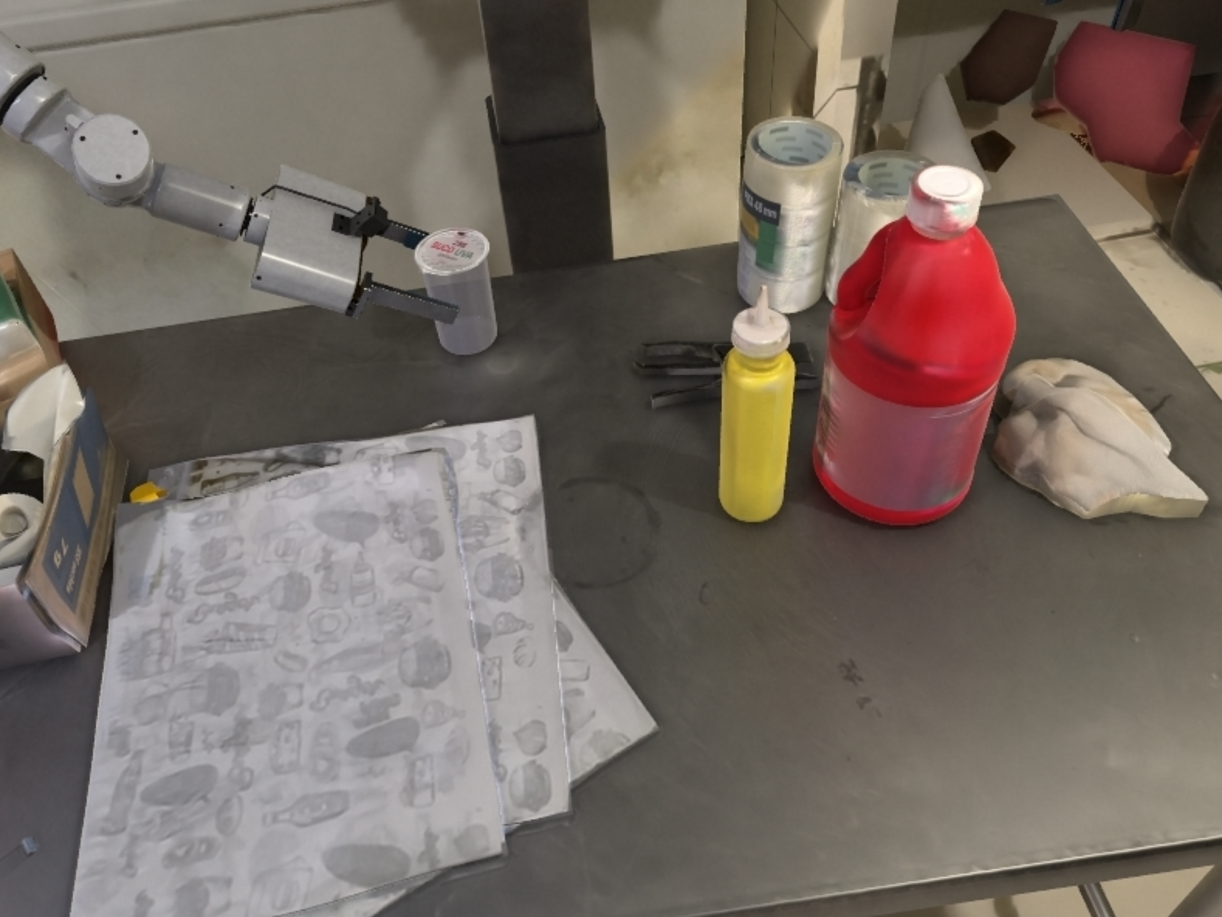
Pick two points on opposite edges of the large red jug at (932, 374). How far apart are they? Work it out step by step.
Actual size ≈ 12.6 cm
Opposite edges: (827, 347), (995, 391)
Apparent size = √((995 − 827)² + (391 − 347)²) = 174 px
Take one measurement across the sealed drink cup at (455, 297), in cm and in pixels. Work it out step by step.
Actual size ≈ 13.1 cm
Opposite edges: (449, 227), (461, 354)
Apparent size = √((461 − 449)² + (354 − 227)²) = 128 px
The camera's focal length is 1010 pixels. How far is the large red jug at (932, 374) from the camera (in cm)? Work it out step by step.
Depth = focal length × actual size / apparent size = 1010 × 12.6 / 174 = 73.1 cm
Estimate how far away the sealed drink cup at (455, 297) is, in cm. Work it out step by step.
Depth = focal length × actual size / apparent size = 1010 × 13.1 / 128 = 103.4 cm
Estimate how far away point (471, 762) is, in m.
0.72
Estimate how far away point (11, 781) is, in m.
0.75
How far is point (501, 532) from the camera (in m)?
0.88
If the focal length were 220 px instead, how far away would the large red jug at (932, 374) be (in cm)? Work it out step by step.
Depth = focal length × actual size / apparent size = 220 × 12.6 / 174 = 15.9 cm
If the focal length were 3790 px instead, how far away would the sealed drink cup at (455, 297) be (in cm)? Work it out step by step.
Depth = focal length × actual size / apparent size = 3790 × 13.1 / 128 = 387.9 cm
